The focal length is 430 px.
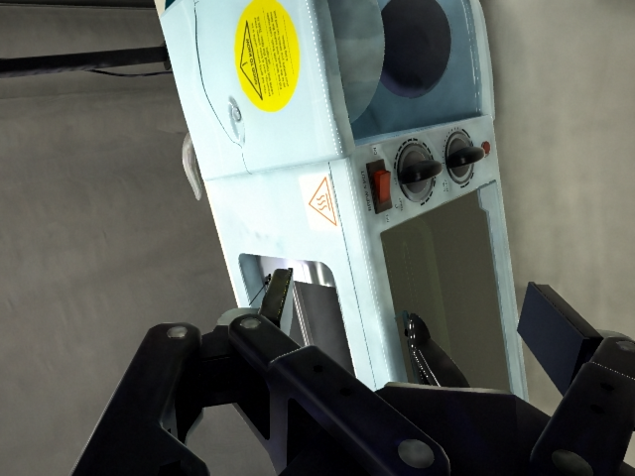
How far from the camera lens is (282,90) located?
0.26 metres

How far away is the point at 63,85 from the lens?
3.517ft

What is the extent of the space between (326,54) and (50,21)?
1.04 meters

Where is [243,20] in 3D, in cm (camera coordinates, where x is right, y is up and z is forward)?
(-4.7, 13.7, 26.8)

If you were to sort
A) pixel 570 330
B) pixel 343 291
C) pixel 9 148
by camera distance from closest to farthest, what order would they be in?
pixel 570 330 → pixel 343 291 → pixel 9 148

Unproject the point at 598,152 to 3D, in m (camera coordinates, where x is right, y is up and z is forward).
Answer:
(0.216, 0.066, 0.326)

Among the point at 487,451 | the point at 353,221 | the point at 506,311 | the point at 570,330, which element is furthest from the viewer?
the point at 506,311

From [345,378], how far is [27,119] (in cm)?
123.0

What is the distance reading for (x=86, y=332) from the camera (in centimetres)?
114.1

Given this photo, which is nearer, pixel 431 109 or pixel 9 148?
pixel 431 109

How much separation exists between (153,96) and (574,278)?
3.879 feet

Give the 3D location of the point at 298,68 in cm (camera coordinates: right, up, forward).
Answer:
(-1.1, 9.7, 24.4)

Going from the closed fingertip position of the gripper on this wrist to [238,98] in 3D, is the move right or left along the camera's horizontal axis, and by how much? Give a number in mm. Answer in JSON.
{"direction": "left", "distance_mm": 89}

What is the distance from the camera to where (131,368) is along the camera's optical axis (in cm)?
9.6

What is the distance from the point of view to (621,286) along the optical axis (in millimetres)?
343

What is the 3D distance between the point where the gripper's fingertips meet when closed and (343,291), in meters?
0.11

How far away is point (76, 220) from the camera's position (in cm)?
111.9

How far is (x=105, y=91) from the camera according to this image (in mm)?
1146

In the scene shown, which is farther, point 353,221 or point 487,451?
point 353,221

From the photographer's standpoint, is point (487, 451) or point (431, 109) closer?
point (487, 451)

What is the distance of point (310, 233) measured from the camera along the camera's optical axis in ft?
0.95

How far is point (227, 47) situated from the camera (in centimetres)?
28.8

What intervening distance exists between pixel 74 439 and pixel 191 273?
1.788 feet

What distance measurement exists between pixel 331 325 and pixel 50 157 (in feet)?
3.26

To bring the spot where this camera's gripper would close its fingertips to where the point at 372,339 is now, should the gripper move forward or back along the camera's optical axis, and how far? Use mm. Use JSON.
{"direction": "forward", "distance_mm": 104}

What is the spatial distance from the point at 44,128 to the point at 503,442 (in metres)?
1.26

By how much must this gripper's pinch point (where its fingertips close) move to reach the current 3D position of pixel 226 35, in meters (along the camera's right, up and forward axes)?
(-0.095, 0.154, 0.112)
